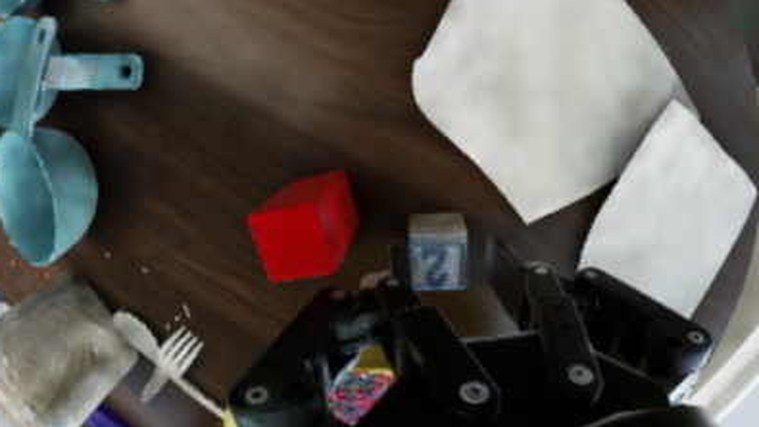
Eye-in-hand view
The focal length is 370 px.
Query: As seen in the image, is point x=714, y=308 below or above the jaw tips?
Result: Below
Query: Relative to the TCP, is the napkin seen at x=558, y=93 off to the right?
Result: Yes
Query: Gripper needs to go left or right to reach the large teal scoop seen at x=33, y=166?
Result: Left
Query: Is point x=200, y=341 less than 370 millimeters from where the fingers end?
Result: Yes
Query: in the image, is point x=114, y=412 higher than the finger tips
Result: No
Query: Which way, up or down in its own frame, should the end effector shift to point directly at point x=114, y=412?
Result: Down
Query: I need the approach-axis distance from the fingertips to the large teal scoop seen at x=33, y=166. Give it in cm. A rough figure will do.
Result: 4 centimeters
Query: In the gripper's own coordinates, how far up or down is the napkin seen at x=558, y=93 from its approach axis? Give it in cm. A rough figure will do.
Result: 8 centimeters up
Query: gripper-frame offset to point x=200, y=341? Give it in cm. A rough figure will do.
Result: 16 centimeters left, 9 centimeters down, 4 centimeters forward
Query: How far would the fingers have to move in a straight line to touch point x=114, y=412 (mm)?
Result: 419 millimeters
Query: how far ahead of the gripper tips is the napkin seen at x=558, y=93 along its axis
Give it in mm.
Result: 13 millimeters
